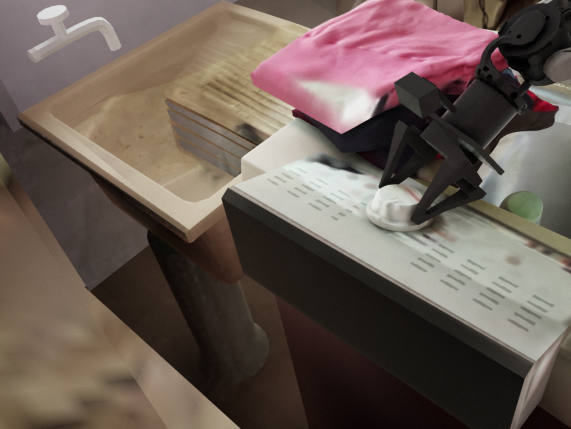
Checking: how far is point 328,36 from my camera right now (centimeters)? Leave out the unit. -> 77.6
quick q: the beige laundry sink near 207,81 under 200 centimetres from the cam? Write 1 for yes and 0 for no. -> 1
Looking at this photo, what's the depth of point 58,35 (centimeters)? Leave out the unit. -> 92.0
the depth at point 22,58 (centimeters)? Leave out the unit. -> 120.1
i need the depth for point 205,366
Measure in centimeters. Leave out the unit. -> 161.8
Quick one: depth of point 544,32 (centimeters)? Leave out the unit. -> 56.0
I'm trying to tell which is farther from the camera, point 48,136 or point 338,269. -> point 48,136
